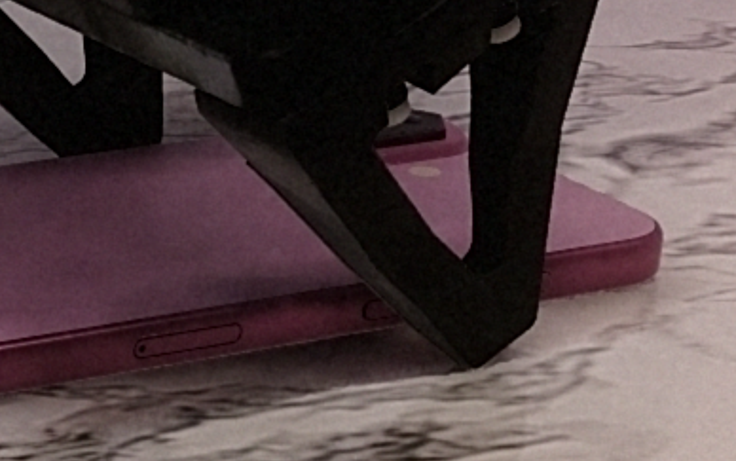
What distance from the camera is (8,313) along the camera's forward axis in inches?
28.19

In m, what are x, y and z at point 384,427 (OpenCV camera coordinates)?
(0.002, 0.029, 0.710)

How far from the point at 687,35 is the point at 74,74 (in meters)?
0.130

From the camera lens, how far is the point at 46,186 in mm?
775

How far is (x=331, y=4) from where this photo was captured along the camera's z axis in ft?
2.208

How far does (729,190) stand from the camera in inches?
32.94

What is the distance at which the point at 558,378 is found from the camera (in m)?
0.737

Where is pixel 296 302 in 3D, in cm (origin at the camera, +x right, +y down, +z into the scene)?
(-1.1, 1.1, 73.6)

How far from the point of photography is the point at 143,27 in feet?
2.247

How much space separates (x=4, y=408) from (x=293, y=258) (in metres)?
0.068

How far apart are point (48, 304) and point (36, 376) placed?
0.017 m

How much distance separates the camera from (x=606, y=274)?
30.54 inches

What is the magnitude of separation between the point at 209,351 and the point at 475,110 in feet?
0.175

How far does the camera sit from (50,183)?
2.549ft

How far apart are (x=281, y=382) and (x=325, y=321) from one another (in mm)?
20

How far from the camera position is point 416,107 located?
2.841ft

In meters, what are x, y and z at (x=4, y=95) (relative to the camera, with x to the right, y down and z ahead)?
(-0.059, -0.022, 0.790)

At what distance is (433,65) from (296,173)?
0.025m
